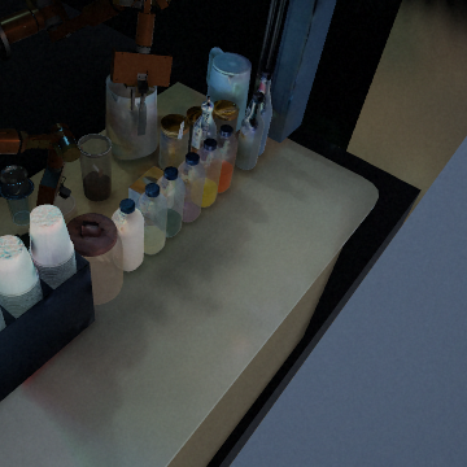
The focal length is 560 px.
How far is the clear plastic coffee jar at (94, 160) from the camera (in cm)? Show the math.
Physical size: about 20.3 cm
Opposite edges: (94, 133), (94, 201)
Size in pixels = 201 - 133 = 68 px
Depth = focal length * physical size / size in pixels = 560 * 20.3 / 68 = 167.2 cm
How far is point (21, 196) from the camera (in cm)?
152.3
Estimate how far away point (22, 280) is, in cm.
111.8
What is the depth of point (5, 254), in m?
1.07
